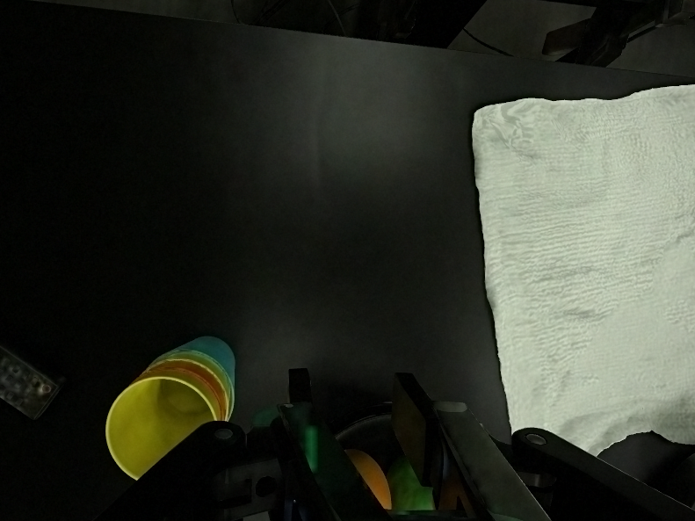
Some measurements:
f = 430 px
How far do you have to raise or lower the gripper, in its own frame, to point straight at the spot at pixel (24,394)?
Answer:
Down 11.3 cm.
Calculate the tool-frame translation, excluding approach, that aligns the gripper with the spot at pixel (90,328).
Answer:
Left 22.0 cm and down 5.2 cm.
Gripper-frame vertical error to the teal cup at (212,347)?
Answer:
Down 5.4 cm.
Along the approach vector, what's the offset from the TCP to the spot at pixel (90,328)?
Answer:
27.5 cm.
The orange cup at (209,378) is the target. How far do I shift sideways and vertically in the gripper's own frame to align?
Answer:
Left 8.0 cm and down 5.7 cm.
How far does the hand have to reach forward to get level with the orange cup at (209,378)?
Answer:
15.6 cm.
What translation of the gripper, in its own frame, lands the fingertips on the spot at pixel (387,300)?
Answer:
Right 8.0 cm, down 2.3 cm and forward 26.0 cm.
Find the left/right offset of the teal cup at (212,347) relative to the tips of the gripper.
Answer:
Left 8.8 cm.
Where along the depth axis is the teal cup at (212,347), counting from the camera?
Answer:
38.5 cm.
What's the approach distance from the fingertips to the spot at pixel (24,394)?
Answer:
25.7 cm.
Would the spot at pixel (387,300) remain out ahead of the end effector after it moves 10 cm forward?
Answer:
Yes.
